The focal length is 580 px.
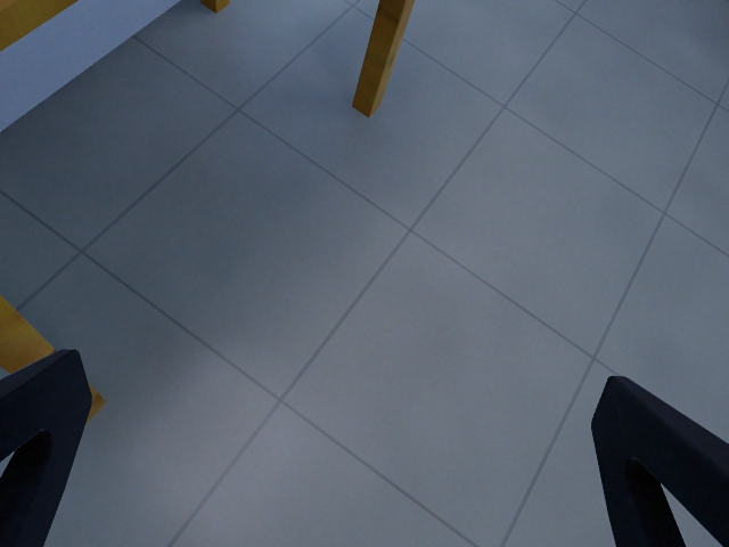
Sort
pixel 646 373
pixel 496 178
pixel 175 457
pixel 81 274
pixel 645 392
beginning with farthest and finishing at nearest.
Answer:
pixel 496 178
pixel 646 373
pixel 81 274
pixel 175 457
pixel 645 392

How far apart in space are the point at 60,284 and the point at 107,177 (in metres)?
0.211

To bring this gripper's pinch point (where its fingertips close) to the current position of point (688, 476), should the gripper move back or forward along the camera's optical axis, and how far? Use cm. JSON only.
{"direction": "back", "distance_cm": 2.9}

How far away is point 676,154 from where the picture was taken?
1.316 metres

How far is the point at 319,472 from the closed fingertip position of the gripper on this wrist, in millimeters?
830

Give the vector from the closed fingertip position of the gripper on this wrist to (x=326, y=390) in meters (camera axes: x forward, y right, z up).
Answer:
(0.830, -0.058, -0.168)

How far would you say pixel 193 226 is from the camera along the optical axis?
39.88 inches

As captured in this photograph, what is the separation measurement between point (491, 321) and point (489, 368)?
0.088 metres

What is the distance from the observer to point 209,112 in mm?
1115

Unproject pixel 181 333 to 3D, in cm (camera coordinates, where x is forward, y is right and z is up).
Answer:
(93.4, -29.5, -9.7)

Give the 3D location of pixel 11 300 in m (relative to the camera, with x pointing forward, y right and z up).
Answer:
(0.903, -0.550, -0.042)

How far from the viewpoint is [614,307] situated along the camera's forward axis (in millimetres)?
1116

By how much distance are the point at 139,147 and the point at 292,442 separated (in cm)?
59.6

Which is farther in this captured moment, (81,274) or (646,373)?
(646,373)

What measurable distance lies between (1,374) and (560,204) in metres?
1.042

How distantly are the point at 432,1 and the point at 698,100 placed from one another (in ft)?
2.264

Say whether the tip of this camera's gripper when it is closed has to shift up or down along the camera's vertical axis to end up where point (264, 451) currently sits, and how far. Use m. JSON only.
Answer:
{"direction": "down", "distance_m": 0.251}

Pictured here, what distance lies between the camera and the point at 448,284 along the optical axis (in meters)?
1.065

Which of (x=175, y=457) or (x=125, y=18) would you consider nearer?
(x=175, y=457)

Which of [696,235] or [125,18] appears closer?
[125,18]

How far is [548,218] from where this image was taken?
1172 mm

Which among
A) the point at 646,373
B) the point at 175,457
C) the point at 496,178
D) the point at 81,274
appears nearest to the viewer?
the point at 175,457

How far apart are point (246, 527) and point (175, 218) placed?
52.1 cm

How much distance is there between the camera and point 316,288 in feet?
3.315

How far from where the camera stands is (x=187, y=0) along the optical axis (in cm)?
121.8

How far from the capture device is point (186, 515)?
0.830 metres

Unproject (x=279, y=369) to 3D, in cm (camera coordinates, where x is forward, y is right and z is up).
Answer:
(94.1, -13.8, -15.7)
